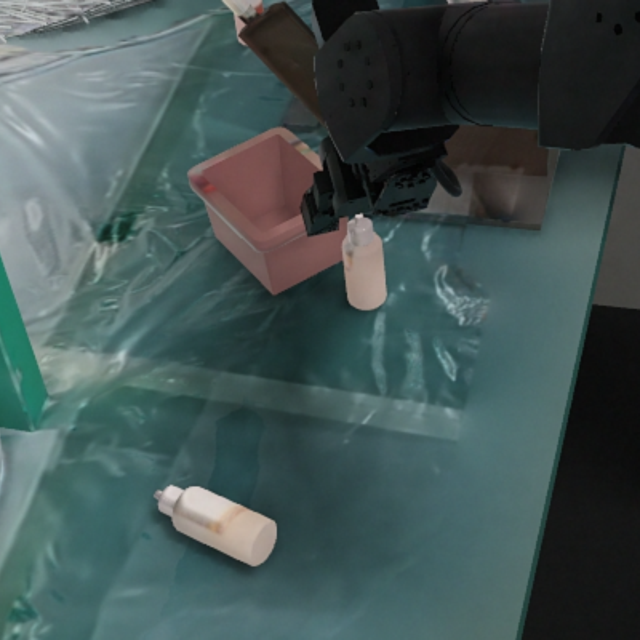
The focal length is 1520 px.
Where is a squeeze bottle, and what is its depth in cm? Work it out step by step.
Pixel: (356, 242)
Opposite edges: (344, 264), (383, 260)
Size in the image = √((383 - 344)² + (264 - 260)²) = 39 px
True size ≈ 3.5 cm
Distance = focal length · true size / size in the image = 1520 · 3.5 / 39 = 136.4 cm
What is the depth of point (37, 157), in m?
1.61
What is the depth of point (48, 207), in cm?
154.6
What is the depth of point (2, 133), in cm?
165.1
